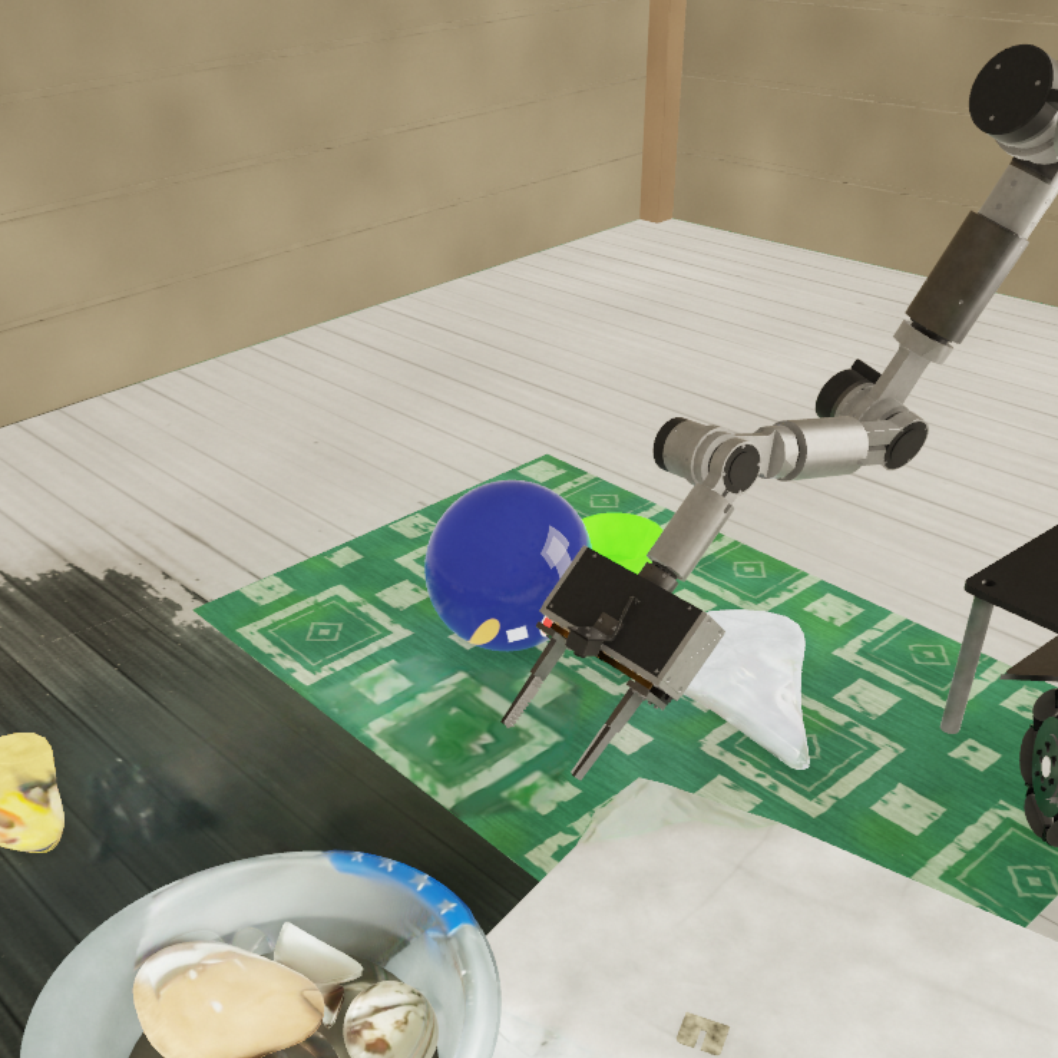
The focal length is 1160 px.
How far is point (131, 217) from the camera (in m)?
2.325
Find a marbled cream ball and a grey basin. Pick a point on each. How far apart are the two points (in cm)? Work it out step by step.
Marbled cream ball: pixel (380, 1022), depth ≈ 101.5 cm
Grey basin: pixel (425, 944), depth ≈ 108.7 cm
Difference in the image plane ≈ 6.4 cm
Depth difference = 108.7 − 101.5 = 7.2 cm
Distance = √(difference in the image plane² + depth difference²) = √(6.4² + 7.2²) = 9.6 cm
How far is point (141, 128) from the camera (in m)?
2.264
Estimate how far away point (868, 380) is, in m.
1.268
